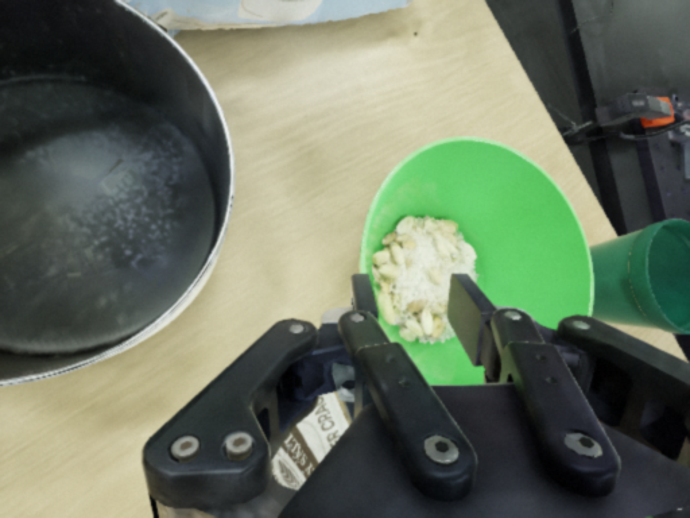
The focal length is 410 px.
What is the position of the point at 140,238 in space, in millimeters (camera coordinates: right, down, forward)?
(-115, -12, 230)

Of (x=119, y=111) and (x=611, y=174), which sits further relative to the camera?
(x=611, y=174)

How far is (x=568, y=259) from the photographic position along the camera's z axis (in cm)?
26.6

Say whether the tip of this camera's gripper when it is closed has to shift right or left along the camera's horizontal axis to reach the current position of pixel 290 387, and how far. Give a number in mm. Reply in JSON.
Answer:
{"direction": "left", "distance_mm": 43}

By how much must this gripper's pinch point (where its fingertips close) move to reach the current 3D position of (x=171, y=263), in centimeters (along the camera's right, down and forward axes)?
(-12.6, -1.2, 6.1)

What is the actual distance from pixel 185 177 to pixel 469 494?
0.745 ft

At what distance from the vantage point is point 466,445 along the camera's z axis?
0.235ft

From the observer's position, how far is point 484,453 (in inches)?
3.07

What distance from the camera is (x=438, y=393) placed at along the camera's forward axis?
0.311ft

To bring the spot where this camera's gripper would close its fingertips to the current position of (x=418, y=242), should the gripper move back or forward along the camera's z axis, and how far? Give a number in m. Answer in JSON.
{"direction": "forward", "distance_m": 0.107}

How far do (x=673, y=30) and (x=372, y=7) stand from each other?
42.4cm

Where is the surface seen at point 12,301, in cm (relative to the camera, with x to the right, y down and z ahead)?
(-16.9, 2.2, 20.7)

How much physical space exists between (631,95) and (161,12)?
0.390 m

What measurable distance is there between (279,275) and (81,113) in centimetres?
14.4

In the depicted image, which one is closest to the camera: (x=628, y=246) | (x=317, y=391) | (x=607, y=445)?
(x=607, y=445)

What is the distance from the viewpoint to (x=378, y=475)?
0.073 metres

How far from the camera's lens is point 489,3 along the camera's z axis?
138.1 cm

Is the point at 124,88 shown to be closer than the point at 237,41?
Yes

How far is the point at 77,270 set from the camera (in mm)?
218

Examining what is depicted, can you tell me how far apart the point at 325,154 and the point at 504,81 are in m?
0.182

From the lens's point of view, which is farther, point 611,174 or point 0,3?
point 611,174

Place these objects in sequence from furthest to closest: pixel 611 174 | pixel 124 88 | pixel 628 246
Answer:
pixel 611 174, pixel 628 246, pixel 124 88

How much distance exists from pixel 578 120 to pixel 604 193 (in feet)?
4.059

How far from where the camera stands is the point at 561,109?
4.668ft

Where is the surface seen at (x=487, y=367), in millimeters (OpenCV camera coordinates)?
(46, 35, 133)

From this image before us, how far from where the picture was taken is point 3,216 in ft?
0.690

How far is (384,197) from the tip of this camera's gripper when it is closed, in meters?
0.083
